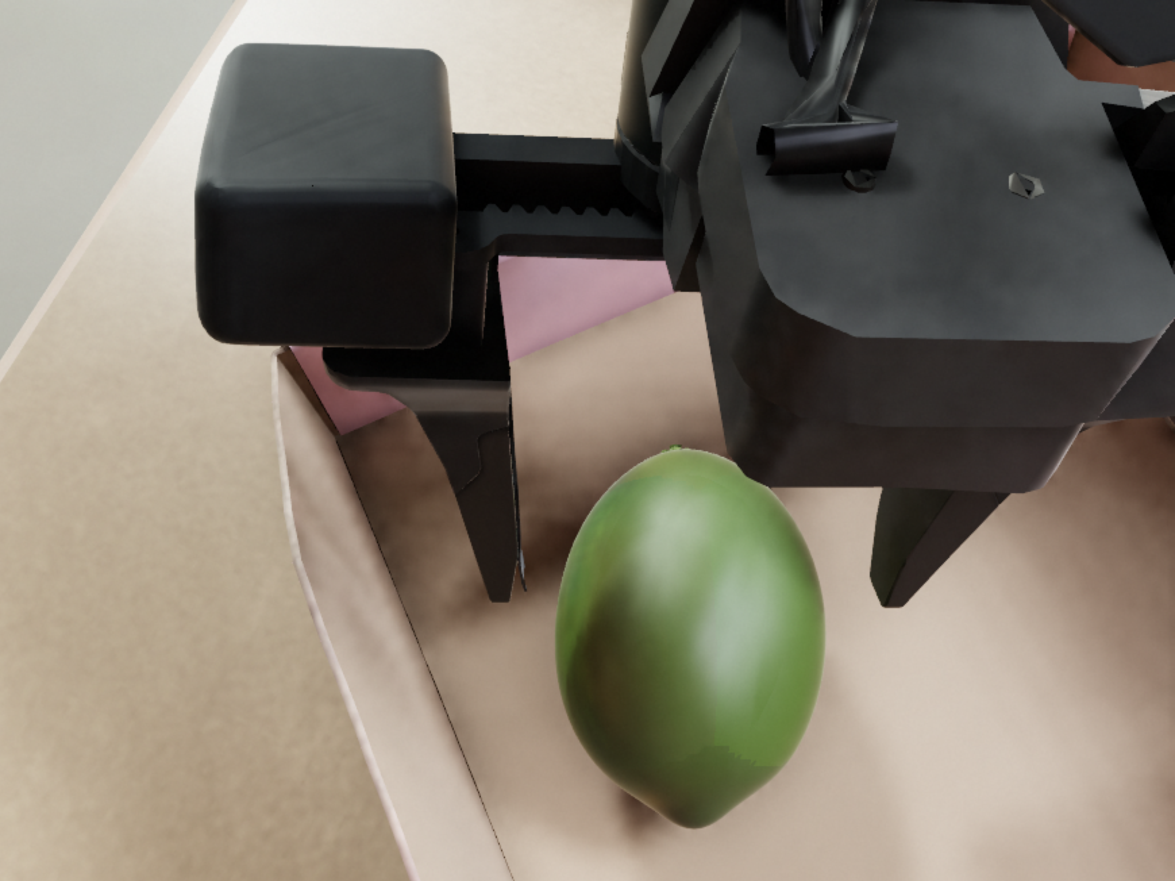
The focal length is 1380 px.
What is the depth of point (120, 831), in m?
0.34
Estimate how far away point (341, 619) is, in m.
0.24
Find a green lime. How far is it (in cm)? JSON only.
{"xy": [685, 583], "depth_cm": 27.5}
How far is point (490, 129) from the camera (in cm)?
39.3
